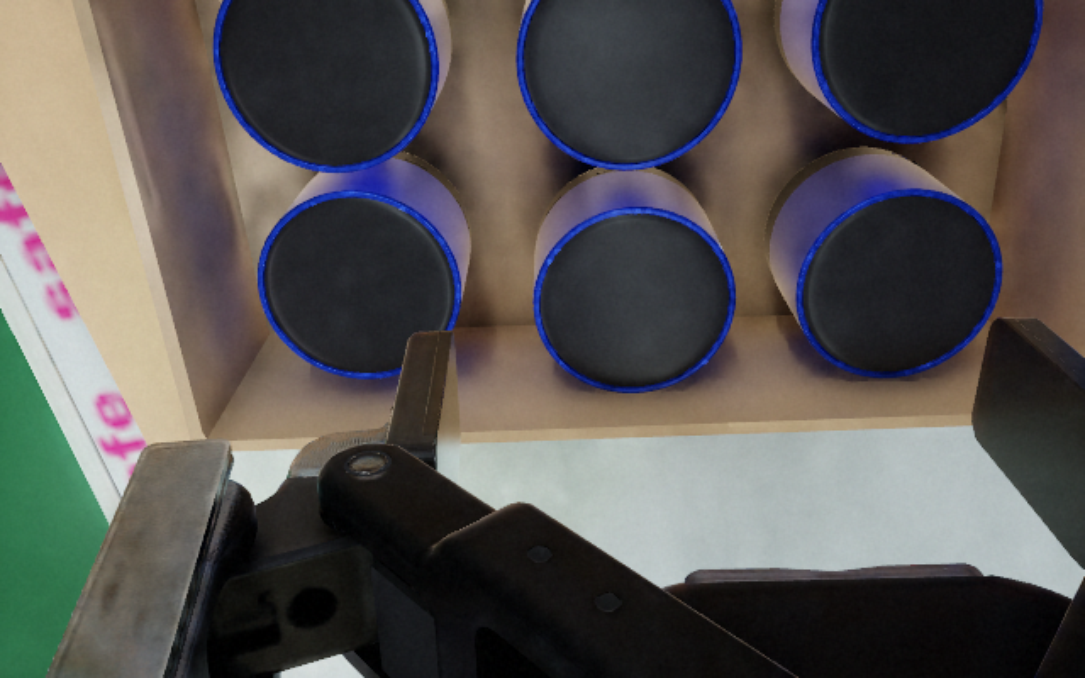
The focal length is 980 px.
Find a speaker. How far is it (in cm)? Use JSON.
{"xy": [648, 287], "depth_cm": 28.4}
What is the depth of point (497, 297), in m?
0.344
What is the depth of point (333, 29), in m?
0.254
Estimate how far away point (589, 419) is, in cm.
28.6
